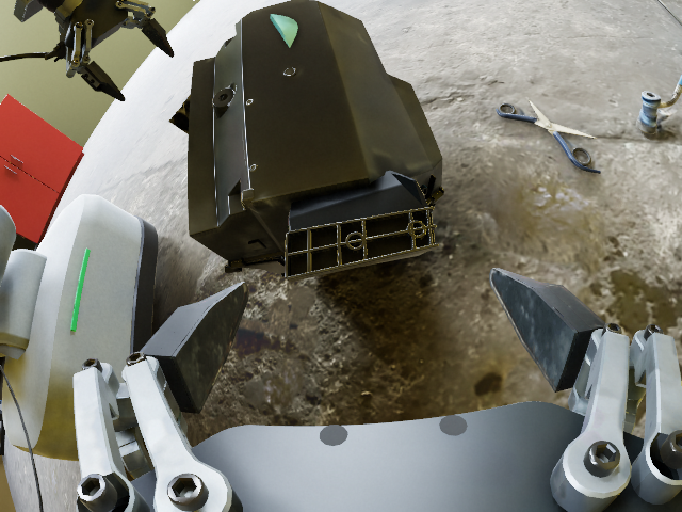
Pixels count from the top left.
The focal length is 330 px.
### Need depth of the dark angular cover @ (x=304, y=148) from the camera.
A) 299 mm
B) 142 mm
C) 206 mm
C

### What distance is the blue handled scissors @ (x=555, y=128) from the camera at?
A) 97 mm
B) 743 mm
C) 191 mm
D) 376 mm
D

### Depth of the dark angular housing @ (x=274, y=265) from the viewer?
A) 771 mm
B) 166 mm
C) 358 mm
C

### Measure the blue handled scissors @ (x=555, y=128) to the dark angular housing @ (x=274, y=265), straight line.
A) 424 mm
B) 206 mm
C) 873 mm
A

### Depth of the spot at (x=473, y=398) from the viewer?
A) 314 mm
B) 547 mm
A

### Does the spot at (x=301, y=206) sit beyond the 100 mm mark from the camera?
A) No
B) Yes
B

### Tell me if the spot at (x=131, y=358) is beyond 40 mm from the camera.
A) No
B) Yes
B

